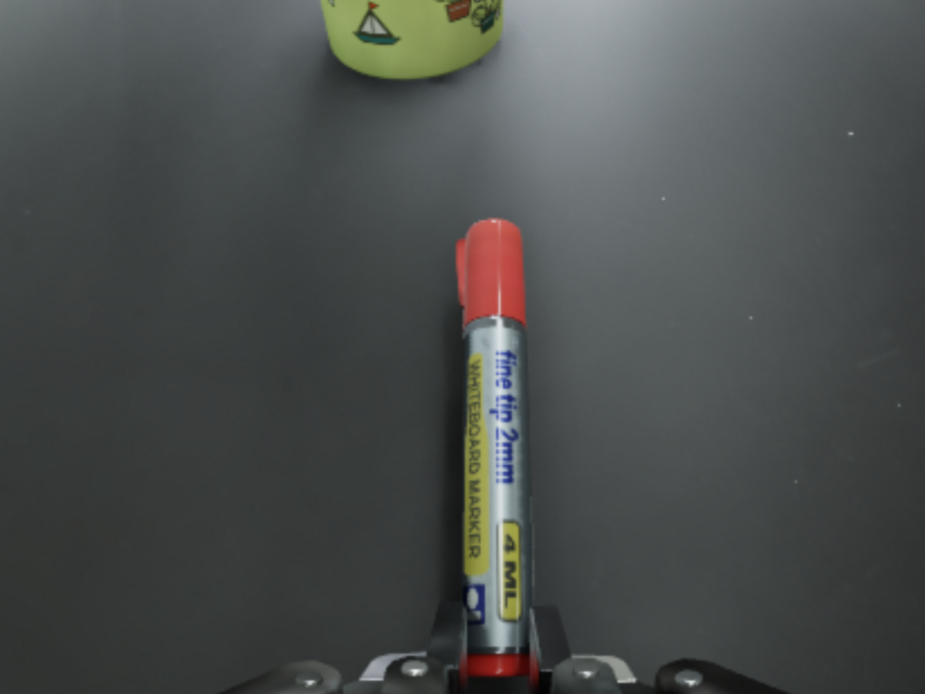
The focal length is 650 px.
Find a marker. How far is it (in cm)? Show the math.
Position in the image: (495, 504)
Edge pixels: (460, 496), (532, 496)
Span in the image = 532 - 460 = 72 px
Actual span: about 1.8 cm
Depth = focal length * actual span / span in the image = 650 * 1.8 / 72 = 16.2 cm
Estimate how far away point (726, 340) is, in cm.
21.3
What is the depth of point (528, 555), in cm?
15.2
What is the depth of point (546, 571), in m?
0.181
